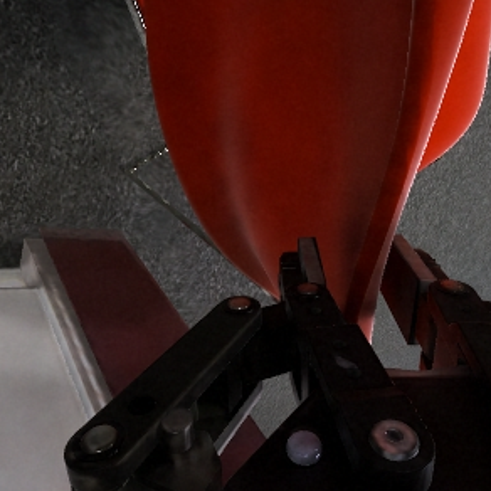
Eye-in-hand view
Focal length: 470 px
Measured left/right from the fingertips, point (244, 184) sits 40 mm to the left.
Straight-line range from the fingertips to point (340, 76): 67 mm.
The Euclidean distance from the gripper fingertips to point (348, 138) is 44 mm.
